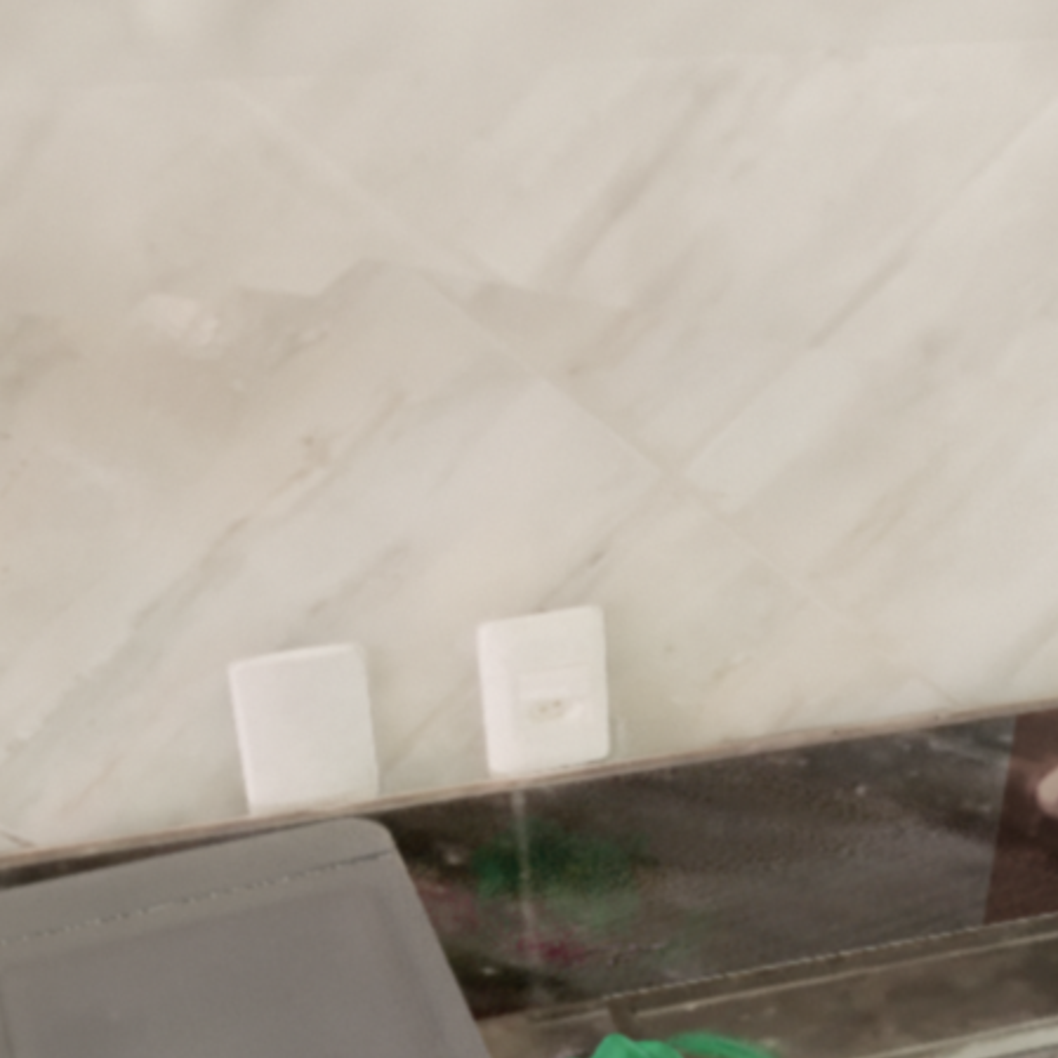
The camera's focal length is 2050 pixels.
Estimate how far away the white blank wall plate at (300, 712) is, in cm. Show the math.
True size ≈ 8.1 cm
Opposite edges: (238, 740), (369, 720)
Size in the image = √((369 - 238)² + (740 - 720)²) = 133 px
Distance from the camera = focal length · true size / size in the image = 2050 · 8.1 / 133 = 124.8 cm
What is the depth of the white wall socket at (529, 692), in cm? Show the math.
True size ≈ 8.1 cm
Opposite edges: (480, 697), (605, 686)
Size in the image = √((605 - 480)² + (697 - 686)²) = 125 px
Distance from the camera = focal length · true size / size in the image = 2050 · 8.1 / 125 = 132.8 cm
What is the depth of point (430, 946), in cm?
97.0
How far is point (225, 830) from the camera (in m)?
1.30
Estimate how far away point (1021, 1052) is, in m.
1.52
